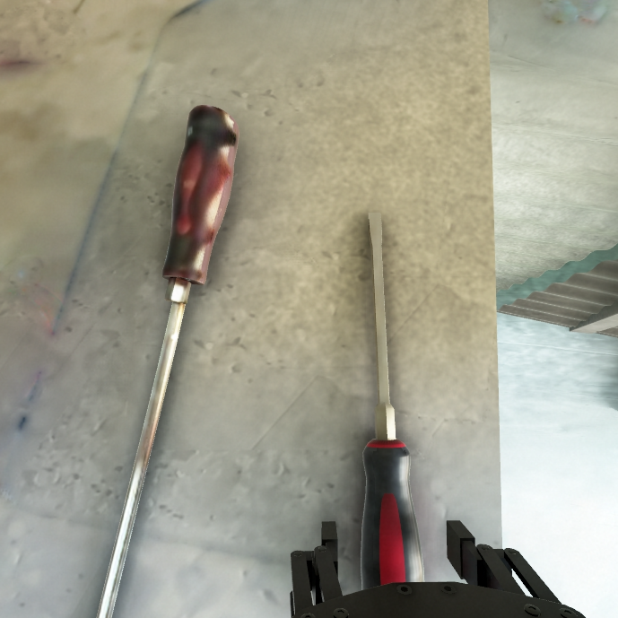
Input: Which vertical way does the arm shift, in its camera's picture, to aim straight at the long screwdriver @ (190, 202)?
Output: up
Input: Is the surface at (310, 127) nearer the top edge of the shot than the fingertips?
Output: yes
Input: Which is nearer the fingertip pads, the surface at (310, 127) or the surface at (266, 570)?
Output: surface at (266, 570)
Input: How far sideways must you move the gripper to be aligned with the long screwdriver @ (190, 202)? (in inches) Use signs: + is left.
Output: 4.2
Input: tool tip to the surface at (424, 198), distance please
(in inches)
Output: 8.0
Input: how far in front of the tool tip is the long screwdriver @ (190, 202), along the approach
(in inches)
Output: 0.4
